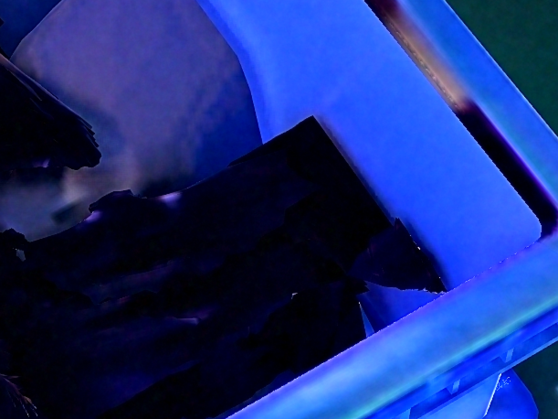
Now determine: point (438, 357) or point (398, 242), which is farther from the camera? Point (398, 242).
Any idea how far point (153, 62) is from point (257, 124)? Roughly is fine. Around 4 cm.
Checking: how far is point (25, 198) from point (398, 242)? Roughly is fine. Around 12 cm.
What is the depth value of point (448, 64)? Roughly is fine. Around 55 cm.
